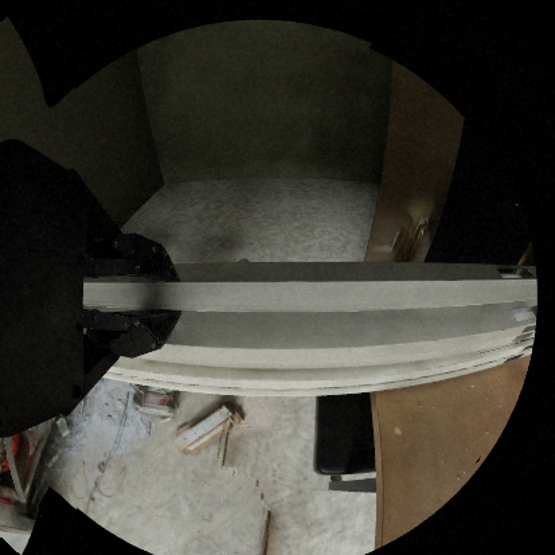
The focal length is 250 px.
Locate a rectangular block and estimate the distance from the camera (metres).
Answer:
(203,434), 0.915 metres

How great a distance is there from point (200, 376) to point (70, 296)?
18.3 centimetres

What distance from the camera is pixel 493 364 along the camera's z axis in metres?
0.237

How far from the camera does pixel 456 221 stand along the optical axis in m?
0.430

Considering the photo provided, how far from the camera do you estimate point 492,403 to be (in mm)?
207

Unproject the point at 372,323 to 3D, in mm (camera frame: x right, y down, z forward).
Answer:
(88, 41, 216)

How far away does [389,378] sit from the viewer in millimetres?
224

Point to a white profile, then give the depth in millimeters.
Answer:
(398, 296), 161 millimeters

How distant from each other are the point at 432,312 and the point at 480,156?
13.84 inches

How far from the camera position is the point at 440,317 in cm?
21.6

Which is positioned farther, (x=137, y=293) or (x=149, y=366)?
(x=149, y=366)

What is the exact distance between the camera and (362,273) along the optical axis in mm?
235

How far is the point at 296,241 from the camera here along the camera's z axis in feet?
6.941

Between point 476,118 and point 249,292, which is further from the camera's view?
point 249,292

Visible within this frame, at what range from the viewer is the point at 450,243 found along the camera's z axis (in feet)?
1.499

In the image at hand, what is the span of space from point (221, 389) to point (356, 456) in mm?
844

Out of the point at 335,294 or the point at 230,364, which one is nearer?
the point at 335,294

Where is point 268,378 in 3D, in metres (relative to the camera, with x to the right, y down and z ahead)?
(-0.008, 0.094, 0.220)

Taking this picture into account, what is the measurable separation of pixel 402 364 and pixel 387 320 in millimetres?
55
